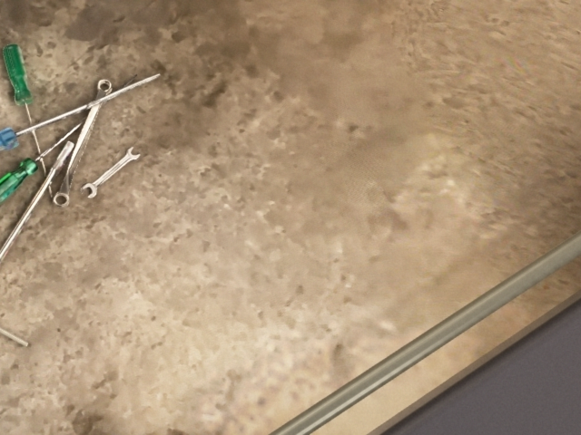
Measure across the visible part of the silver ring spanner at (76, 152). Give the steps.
Real span ≈ 16.7 cm
Edge pixels: (58, 208), (92, 107)
Apparent span = √((92 − 58)² + (208 − 107)²) = 107 px
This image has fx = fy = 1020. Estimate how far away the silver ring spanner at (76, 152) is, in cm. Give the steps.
Depth = focal length × real span ÷ apparent span = 1020 × 16.7 ÷ 107 = 159.2 cm
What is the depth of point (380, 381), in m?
1.28
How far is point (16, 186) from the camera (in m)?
1.53
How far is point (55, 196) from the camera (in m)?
1.55
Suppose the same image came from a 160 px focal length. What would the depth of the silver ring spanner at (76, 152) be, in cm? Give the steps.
Depth = focal length × real span ÷ apparent span = 160 × 16.7 ÷ 107 = 25.0 cm
